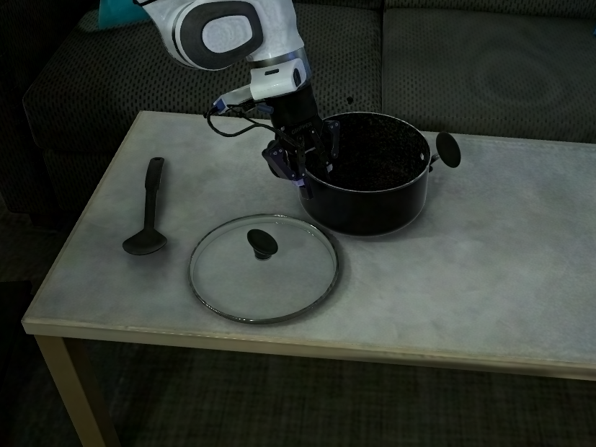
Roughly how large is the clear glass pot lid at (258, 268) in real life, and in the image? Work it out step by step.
Actual size: about 23.3 cm
Opposite edges: (187, 268), (338, 268)
Size in pixels = 338 - 187 = 151 px
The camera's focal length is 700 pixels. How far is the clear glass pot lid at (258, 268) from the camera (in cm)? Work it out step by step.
Distance from the camera = focal length * actual size / size in pixels = 700 * 23.3 / 151 = 108.0 cm
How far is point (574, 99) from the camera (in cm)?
153.4
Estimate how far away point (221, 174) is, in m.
1.276
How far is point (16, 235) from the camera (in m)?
1.765
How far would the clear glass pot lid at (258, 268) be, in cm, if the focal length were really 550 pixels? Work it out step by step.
Distance from the camera = focal length * actual size / size in pixels = 550 * 23.3 / 151 = 84.9 cm
